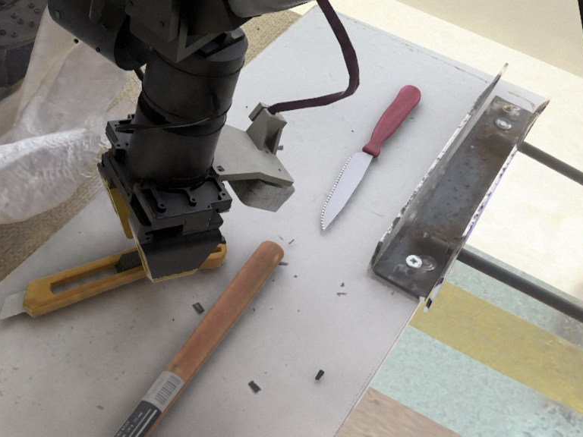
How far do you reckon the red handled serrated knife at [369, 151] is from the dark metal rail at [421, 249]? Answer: 11.3 centimeters.
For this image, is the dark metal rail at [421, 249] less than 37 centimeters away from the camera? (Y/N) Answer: N.
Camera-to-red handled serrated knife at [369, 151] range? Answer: 71.1 centimeters.
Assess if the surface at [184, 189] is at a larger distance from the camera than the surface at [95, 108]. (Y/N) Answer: N.
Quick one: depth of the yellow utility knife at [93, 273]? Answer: 58.5 centimeters.
